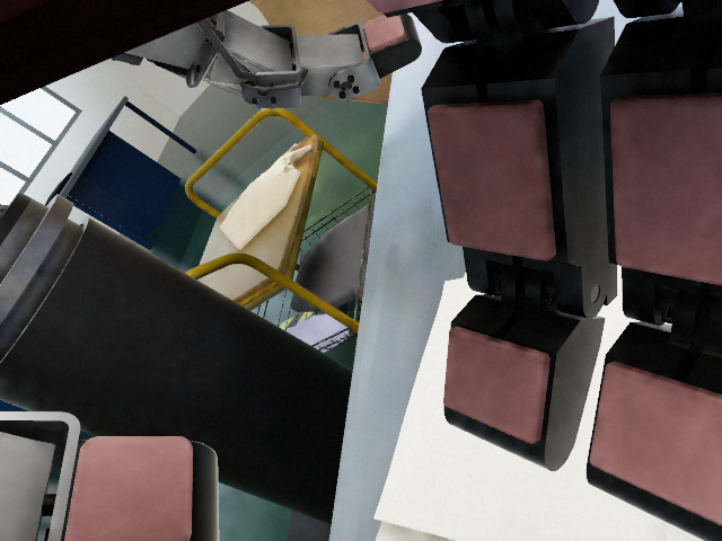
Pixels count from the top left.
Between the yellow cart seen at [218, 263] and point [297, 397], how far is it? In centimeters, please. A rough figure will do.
57cm
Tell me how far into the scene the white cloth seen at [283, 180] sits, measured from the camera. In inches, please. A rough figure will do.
54in
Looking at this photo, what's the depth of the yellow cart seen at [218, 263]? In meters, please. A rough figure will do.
1.06m
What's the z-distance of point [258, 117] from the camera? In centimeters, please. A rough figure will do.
143cm
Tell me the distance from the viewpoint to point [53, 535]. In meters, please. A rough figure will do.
0.10m
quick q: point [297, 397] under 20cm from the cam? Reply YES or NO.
NO
